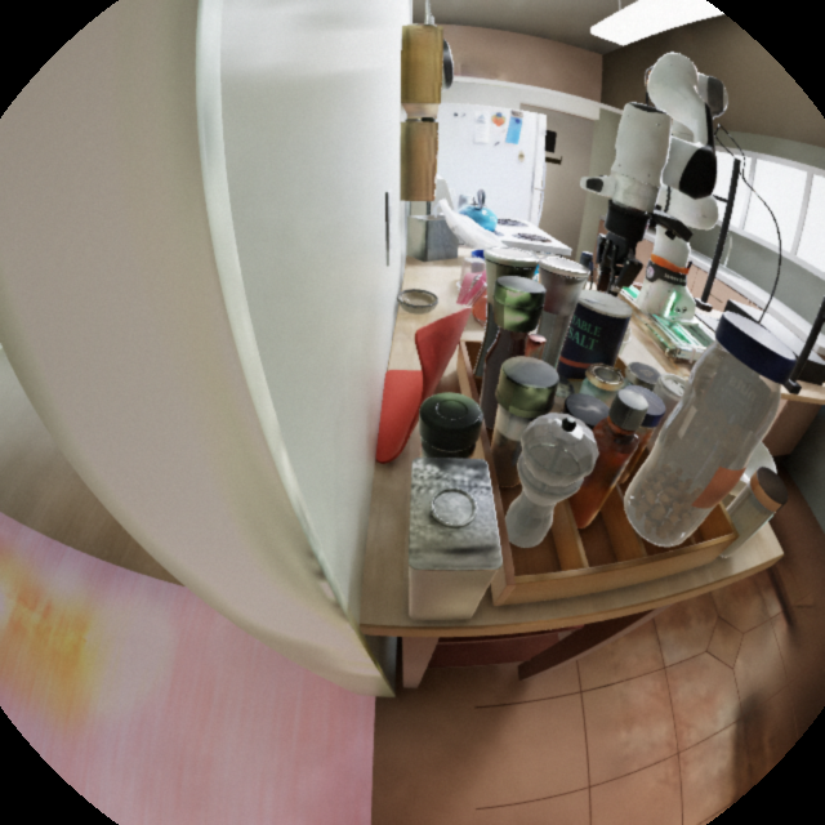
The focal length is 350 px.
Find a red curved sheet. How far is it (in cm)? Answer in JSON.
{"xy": [400, 414], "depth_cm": 44.0}
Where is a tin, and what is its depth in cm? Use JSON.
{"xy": [463, 561], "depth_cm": 18.2}
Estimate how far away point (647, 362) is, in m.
0.574
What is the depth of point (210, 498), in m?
0.108
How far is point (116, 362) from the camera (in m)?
0.071
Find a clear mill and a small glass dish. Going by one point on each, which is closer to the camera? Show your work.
Clear mill: pixel (539, 468), depth ≈ 22.0 cm
Small glass dish: pixel (419, 298), depth ≈ 72.6 cm
Compare the depths: 22.0 < 72.6
Closer: clear mill
